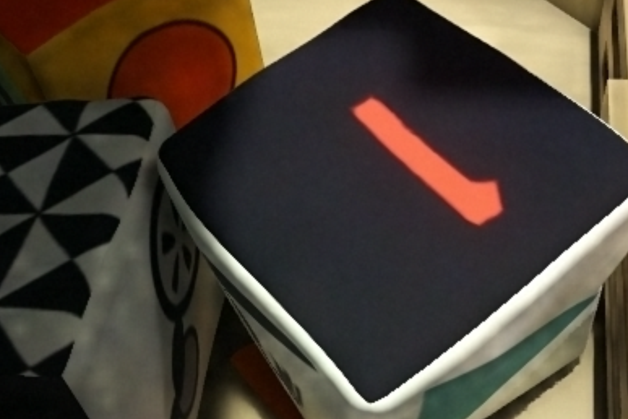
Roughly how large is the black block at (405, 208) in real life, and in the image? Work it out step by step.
Physical span ≈ 9.8 cm
Edge pixels: (298, 47), (527, 389)
Span in pixels = √((527 − 298)² + (389 − 47)²) = 412 px
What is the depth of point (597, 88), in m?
0.28
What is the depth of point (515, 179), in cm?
15.1
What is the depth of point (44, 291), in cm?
15.0
